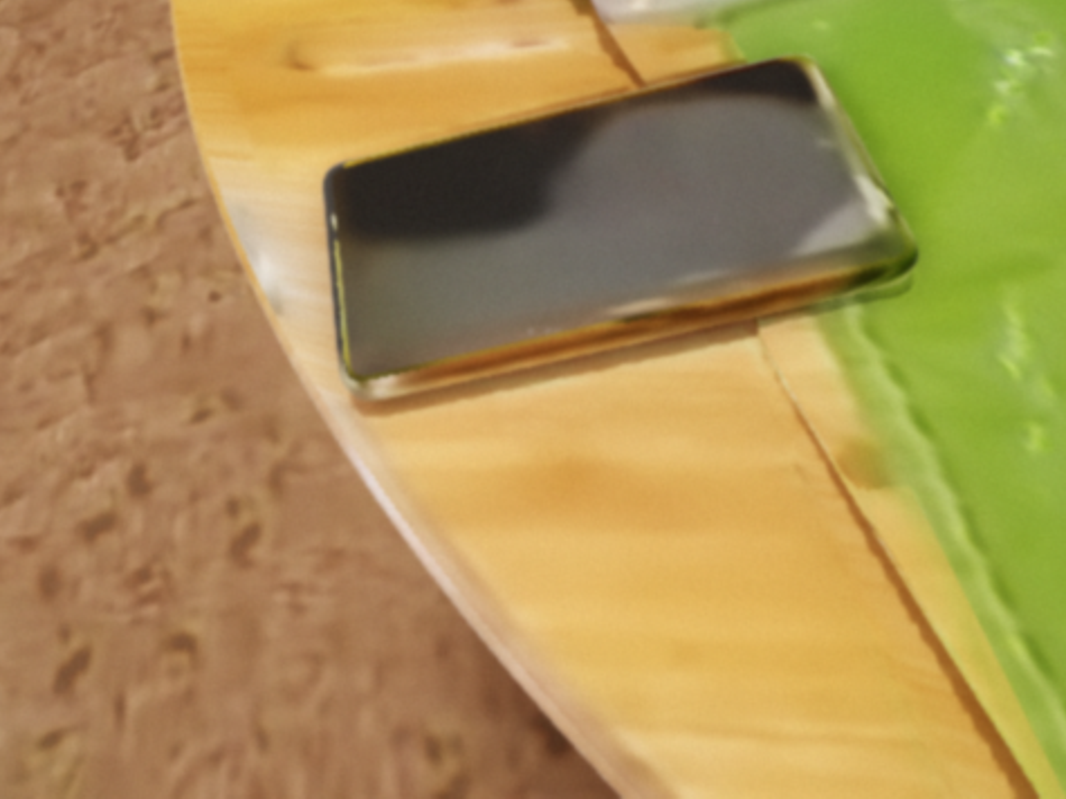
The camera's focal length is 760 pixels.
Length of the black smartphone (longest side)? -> 156 mm
